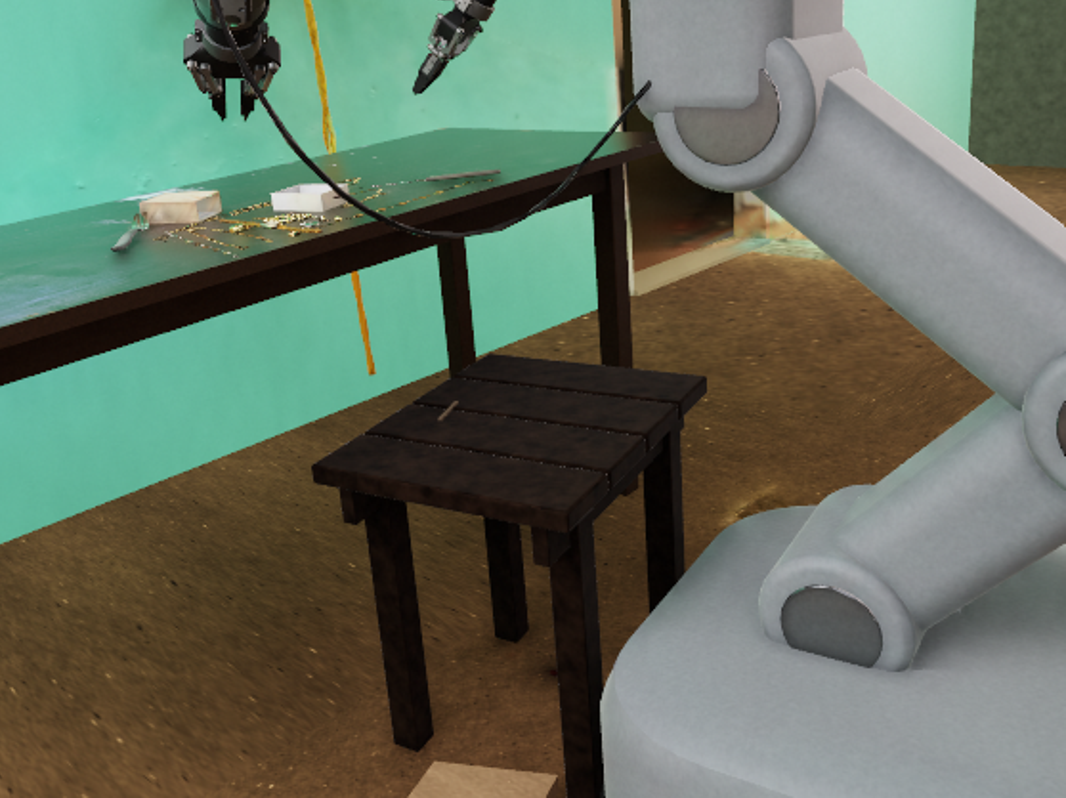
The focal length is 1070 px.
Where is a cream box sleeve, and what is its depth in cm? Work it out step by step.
Location: (159, 209)
Edges: (139, 209), (221, 205)
Size in the image = sqrt((221 - 139)**2 + (209 - 205)**2) = 82 px
Real size ~ 11.2 cm
Distance = focal length * real size / size in the image = 1070 * 11.2 / 82 = 146.1 cm
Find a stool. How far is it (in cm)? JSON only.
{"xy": [522, 411], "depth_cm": 135.5}
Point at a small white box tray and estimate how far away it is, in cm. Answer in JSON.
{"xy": [310, 203], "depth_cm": 143.8}
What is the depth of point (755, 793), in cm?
94.9
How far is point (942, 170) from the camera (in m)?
0.922
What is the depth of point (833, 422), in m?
2.285
